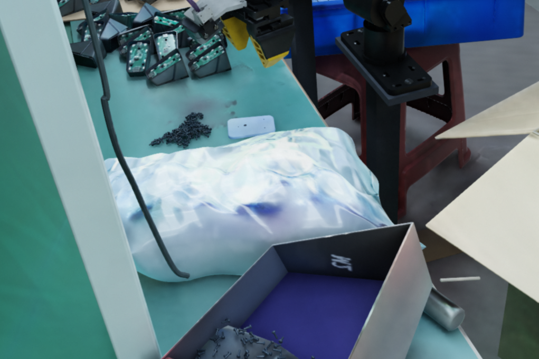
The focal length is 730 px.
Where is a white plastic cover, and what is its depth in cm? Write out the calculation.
Position in the image: (249, 127)
Edges: (227, 129), (274, 123)
Span in the image = sqrt((274 - 227)^2 + (129 - 123)^2) = 47 px
Actual span: about 7.1 cm
Depth = focal length * actual span / span in the image = 730 * 7.1 / 47 = 110.3 cm
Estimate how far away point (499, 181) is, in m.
0.841
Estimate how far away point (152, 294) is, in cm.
85.6
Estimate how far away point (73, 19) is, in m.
1.487
